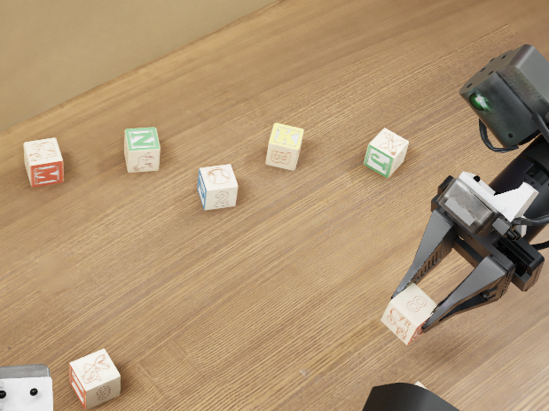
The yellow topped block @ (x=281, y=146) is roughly 3.0cm across.
